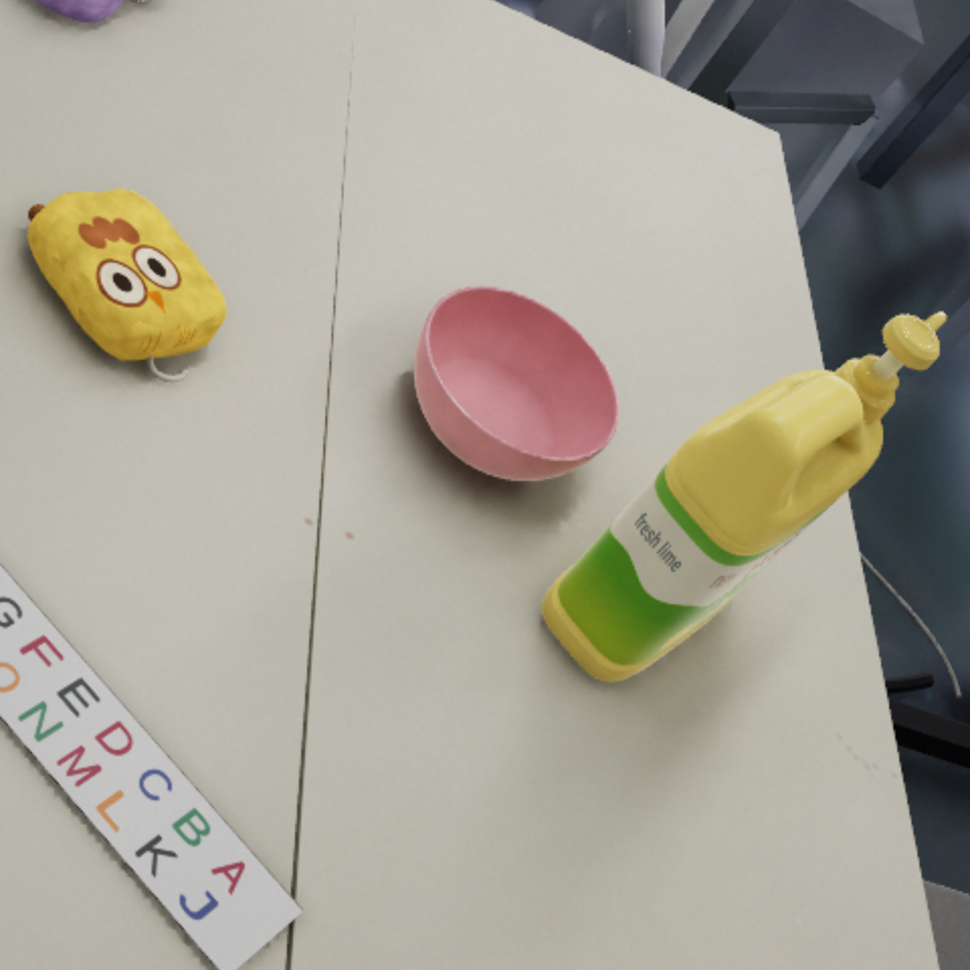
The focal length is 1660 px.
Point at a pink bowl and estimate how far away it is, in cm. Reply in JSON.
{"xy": [473, 378], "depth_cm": 104.5}
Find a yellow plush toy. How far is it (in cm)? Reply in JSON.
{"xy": [138, 271], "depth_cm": 89.6}
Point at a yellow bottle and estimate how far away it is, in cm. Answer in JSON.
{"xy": [667, 578], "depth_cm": 88.8}
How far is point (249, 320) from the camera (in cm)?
97.8
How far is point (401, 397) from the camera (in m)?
1.006
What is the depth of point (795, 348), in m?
1.259
